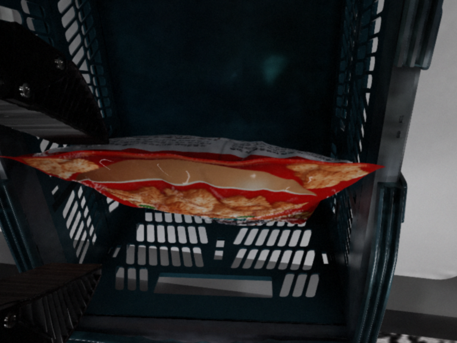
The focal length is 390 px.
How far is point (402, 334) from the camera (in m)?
1.54
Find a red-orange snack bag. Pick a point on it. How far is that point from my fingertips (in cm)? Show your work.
Where the fingertips would meet: pixel (84, 203), depth ~ 18.9 cm
Red-orange snack bag: pixel (197, 183), depth ~ 18.2 cm
Ahead = object depth - fingertip depth = 18.2 - 18.9 = -0.7 cm
Right of the fingertips ~ 5.6 cm
Down from the fingertips ~ -1.0 cm
Straight-line distance = sqrt(ahead**2 + right**2 + down**2) = sqrt((-0.7)**2 + 5.6**2 + (-1.0)**2) = 5.7 cm
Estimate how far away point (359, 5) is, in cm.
22.1
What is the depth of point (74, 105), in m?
0.16
